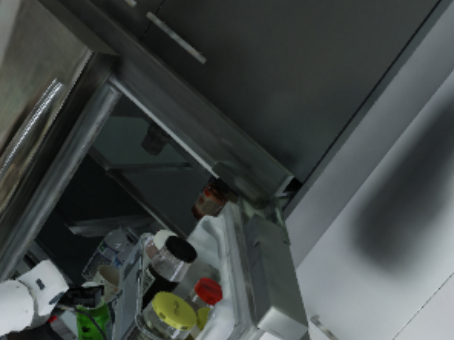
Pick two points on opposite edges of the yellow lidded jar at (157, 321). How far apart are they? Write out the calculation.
Real span ≈ 8.3 cm
Endpoints: (142, 311), (184, 339)
Span in the image = √((184 − 142)² + (339 − 311)²) = 50 px
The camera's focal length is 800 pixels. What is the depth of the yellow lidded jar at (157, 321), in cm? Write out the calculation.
Depth = focal length × real span / span in the image = 800 × 8.3 / 50 = 132.8 cm
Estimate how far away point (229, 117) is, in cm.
169.8
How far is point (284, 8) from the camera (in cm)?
158.6
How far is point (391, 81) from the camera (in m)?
1.522
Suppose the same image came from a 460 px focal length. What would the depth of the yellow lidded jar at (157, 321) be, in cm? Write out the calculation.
Depth = focal length × real span / span in the image = 460 × 8.3 / 50 = 76.4 cm
